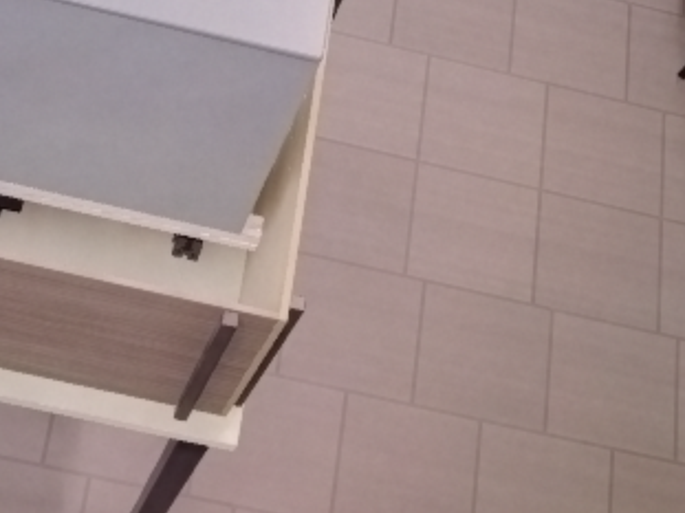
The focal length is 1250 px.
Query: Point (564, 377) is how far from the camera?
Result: approximately 9.5 feet
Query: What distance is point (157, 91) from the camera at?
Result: approximately 4.9 feet
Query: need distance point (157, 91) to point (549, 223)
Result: approximately 5.6 feet
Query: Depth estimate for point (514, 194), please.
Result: approximately 10.0 feet
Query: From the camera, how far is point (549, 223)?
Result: approximately 10.0 feet
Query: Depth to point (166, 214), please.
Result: approximately 5.7 feet
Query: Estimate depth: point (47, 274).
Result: approximately 4.7 feet
